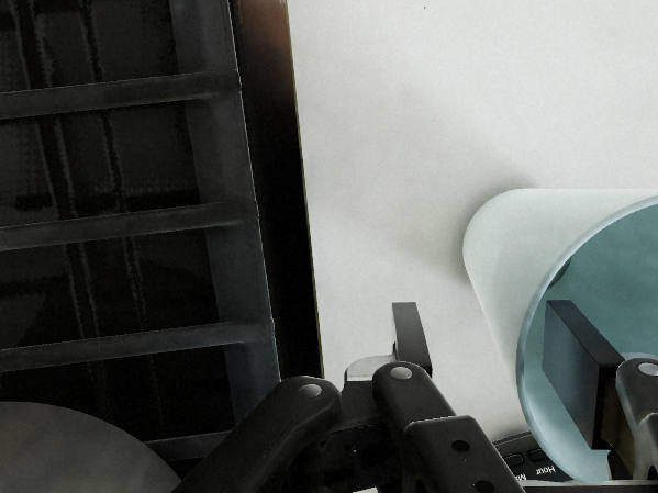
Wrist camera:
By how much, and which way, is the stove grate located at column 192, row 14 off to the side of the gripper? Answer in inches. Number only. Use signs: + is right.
-3.8

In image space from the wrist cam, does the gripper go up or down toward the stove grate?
up

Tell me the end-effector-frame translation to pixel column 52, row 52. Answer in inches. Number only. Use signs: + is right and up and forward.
(-6.7, 3.0, 4.7)

